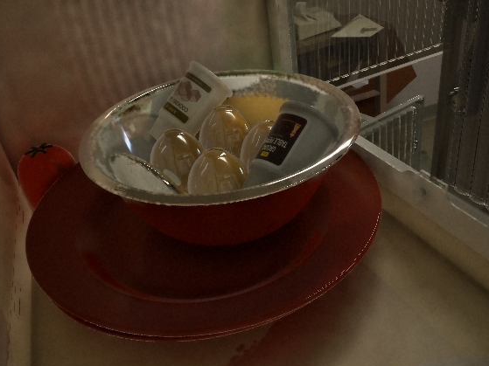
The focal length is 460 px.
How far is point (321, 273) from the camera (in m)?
0.272
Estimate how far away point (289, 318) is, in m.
0.288
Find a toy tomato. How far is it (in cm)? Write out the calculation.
Pixel: (37, 173)
Edge pixels: (21, 189), (60, 146)
Size in pixels = sqrt((60 - 21)^2 + (189 - 146)^2) = 58 px
True size: about 5.1 cm
Distance = focal length * true size / size in pixels = 460 * 5.1 / 58 = 40.4 cm
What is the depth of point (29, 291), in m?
0.351
